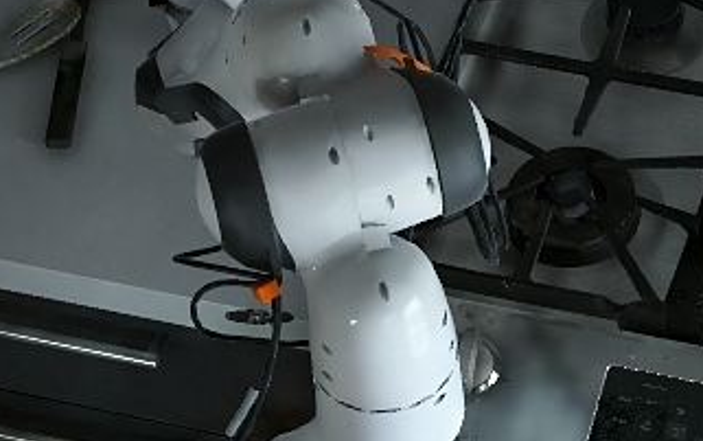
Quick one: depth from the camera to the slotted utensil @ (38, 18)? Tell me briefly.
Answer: About 4.70 metres from the camera.
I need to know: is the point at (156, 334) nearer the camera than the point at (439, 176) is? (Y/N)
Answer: N.
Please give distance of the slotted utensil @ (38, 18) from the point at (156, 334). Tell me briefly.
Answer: Around 0.34 metres, point to point.
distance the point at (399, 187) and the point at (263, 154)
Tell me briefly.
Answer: Straight line: 0.10 metres.
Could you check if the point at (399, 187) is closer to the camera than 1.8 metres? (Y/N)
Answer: N.
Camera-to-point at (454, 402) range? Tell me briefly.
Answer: 3.90 metres.
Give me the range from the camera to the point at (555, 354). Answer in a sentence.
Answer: It's 4.37 metres away.
